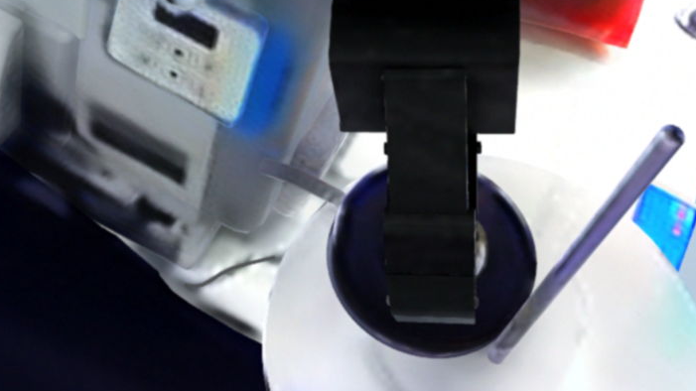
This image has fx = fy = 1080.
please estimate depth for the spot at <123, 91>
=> approx. 0.512 m
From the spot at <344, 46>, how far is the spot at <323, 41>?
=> approx. 0.147 m
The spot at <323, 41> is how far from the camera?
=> approx. 0.447 m
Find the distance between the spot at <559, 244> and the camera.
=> approx. 0.476 m
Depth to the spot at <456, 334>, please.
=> approx. 0.424 m
